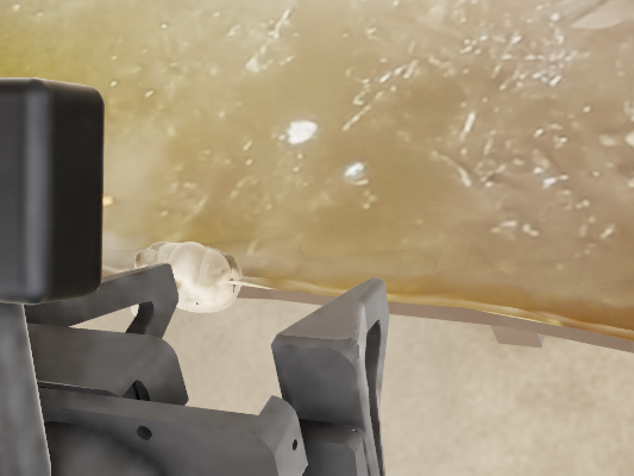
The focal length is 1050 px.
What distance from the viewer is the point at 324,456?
24.4 centimetres

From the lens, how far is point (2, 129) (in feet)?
0.630

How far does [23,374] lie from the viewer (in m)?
0.211

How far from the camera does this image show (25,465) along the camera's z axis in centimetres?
21.4

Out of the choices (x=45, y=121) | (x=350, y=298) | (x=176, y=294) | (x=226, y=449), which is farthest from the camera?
(x=176, y=294)

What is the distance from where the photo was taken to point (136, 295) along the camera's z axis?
32.3 centimetres

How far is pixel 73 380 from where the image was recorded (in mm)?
243

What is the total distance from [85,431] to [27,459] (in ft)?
0.067

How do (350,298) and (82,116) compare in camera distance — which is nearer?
(82,116)

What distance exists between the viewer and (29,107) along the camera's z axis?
7.49 inches

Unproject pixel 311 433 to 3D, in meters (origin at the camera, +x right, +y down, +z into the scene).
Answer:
(-0.001, 0.046, 0.245)

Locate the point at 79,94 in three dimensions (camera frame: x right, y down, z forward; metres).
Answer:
(-0.045, -0.027, 0.200)

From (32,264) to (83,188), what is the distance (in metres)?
0.019

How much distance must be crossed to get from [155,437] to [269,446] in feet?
0.091

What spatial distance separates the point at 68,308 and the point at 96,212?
9.5cm

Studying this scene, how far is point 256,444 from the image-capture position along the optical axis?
21.7 cm

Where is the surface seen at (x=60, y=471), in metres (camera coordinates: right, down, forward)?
(-0.054, 0.049, 0.223)

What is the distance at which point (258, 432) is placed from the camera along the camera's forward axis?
8.53 inches

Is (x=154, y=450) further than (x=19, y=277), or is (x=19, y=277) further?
(x=154, y=450)

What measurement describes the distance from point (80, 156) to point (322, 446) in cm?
8.9

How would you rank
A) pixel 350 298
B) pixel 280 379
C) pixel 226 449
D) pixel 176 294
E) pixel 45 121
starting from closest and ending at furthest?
1. pixel 45 121
2. pixel 226 449
3. pixel 280 379
4. pixel 350 298
5. pixel 176 294

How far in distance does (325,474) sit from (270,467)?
1.22 inches

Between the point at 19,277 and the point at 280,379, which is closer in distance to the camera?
the point at 19,277
